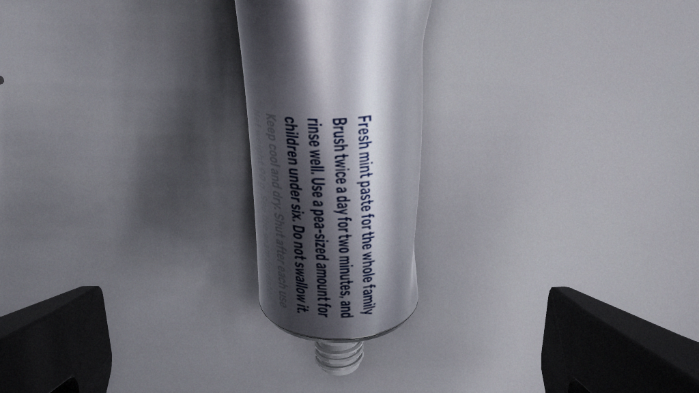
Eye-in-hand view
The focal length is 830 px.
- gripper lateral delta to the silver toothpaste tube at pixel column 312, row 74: Left 0.1in.
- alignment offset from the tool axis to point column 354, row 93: Right 0.2in, then up 0.9in.
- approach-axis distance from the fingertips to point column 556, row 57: 2.5in.
